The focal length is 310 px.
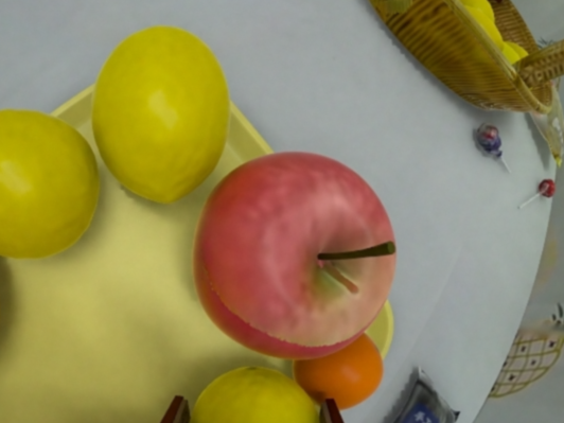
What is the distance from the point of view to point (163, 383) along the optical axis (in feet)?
0.416

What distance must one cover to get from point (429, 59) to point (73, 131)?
10.91 inches

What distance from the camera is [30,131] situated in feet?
0.248

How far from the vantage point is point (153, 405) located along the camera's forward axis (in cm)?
12.2

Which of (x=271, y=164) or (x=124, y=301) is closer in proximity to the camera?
(x=271, y=164)

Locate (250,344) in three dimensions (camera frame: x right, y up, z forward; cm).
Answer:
(-1.0, -4.4, 9.6)

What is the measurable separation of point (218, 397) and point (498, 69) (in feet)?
0.953

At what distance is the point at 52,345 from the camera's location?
4.26 inches

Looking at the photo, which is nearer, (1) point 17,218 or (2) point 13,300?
(1) point 17,218

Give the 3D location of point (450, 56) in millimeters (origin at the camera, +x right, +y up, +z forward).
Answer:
(145, 131, 215)

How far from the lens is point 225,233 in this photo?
9.1 cm

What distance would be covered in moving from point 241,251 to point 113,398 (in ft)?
0.356

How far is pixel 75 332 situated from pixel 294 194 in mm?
119

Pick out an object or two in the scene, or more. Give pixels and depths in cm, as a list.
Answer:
- purple lollipop (485, 140): 25.0 cm
- red apple (321, 232): 10.0 cm
- yellow lemon (37, 203): 7.6 cm

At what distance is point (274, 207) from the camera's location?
9.0 centimetres

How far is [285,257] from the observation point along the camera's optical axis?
0.292ft

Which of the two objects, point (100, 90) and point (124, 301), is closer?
point (100, 90)

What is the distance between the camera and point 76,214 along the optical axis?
0.298ft
